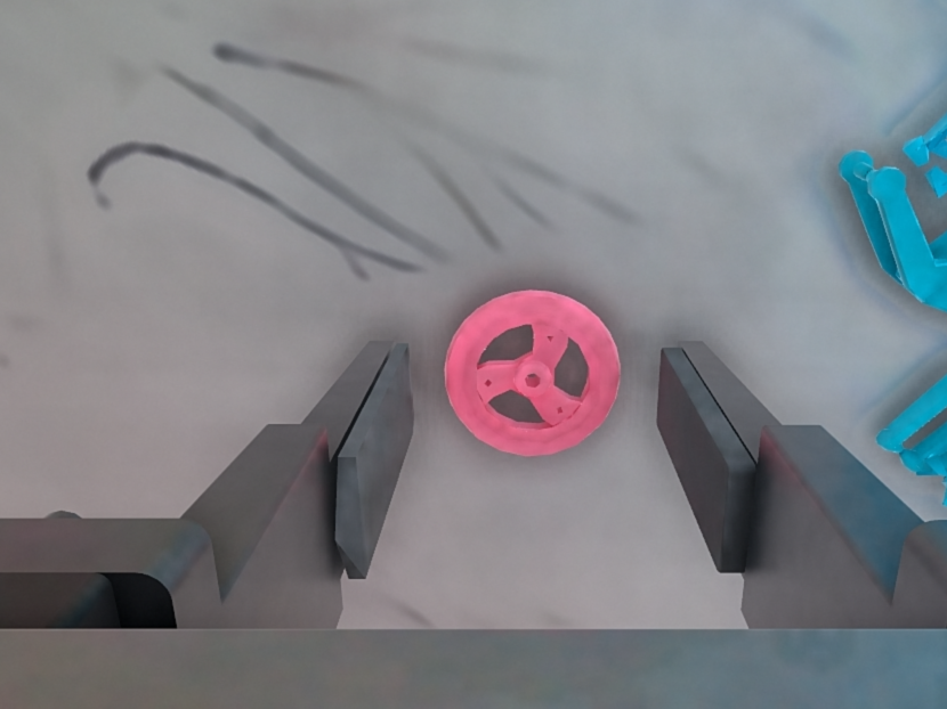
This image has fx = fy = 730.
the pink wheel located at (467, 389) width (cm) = 3.0
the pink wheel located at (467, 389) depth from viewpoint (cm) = 12.7
